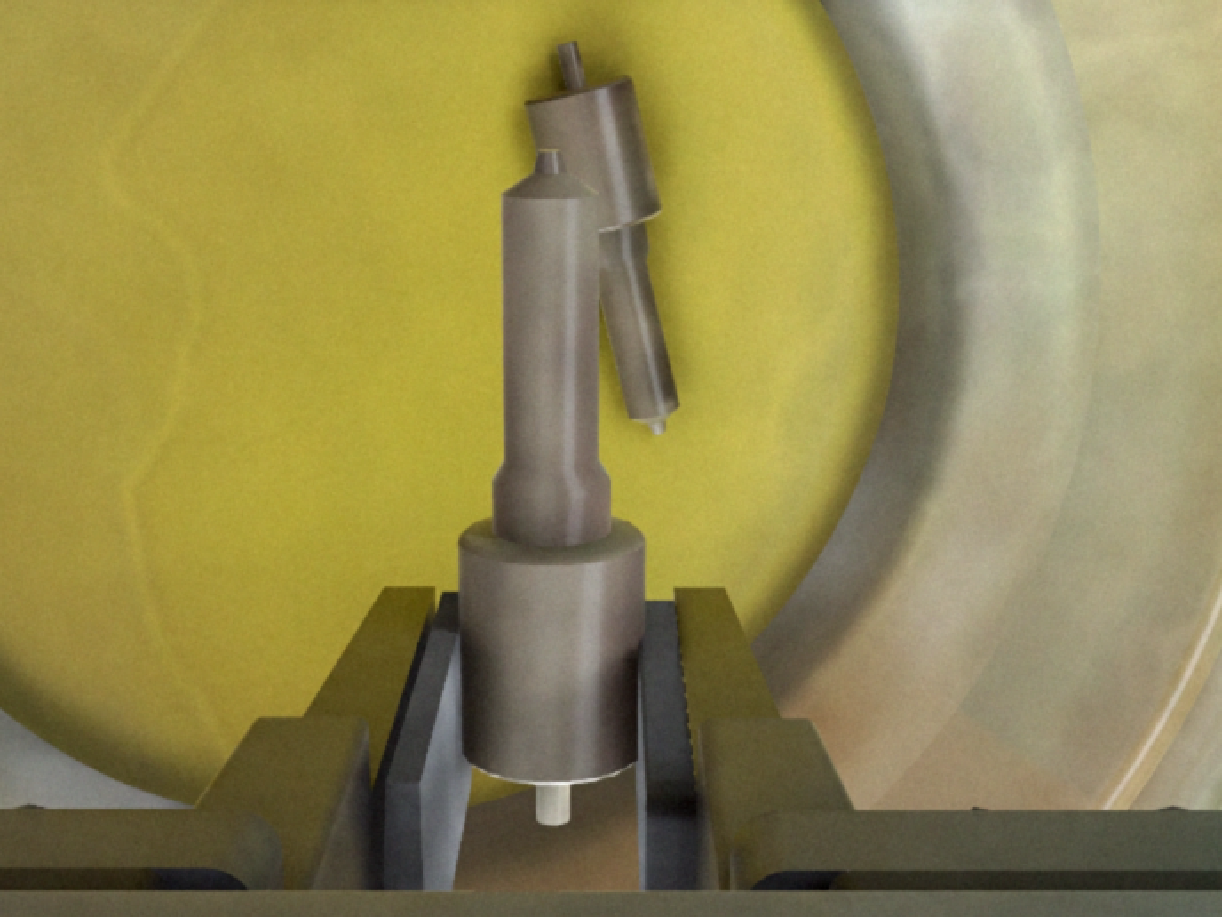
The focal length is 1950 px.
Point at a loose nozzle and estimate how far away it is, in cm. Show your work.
Pixel: (563, 697)
Opposite edges: (551, 149), (551, 824)
Apparent size = 824 − 149 = 675 px
True size ≈ 5.0 cm
Distance = focal length × true size / apparent size = 1950 × 5.0 / 675 = 14.4 cm
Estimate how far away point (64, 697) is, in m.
0.25
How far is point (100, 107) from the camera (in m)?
0.23
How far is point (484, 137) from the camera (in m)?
0.24
